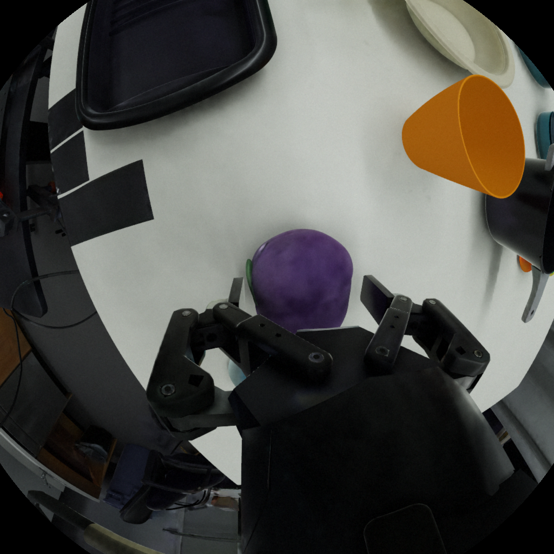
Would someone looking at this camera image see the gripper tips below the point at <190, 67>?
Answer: Yes.
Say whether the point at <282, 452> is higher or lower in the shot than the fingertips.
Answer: Lower.
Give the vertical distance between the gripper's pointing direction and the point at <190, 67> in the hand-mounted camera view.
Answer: Up: 170mm.
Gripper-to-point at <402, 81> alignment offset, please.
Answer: Right: 87mm, up: 173mm.
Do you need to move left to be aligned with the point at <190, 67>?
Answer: Yes.
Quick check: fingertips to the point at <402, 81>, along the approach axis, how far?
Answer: 13mm.
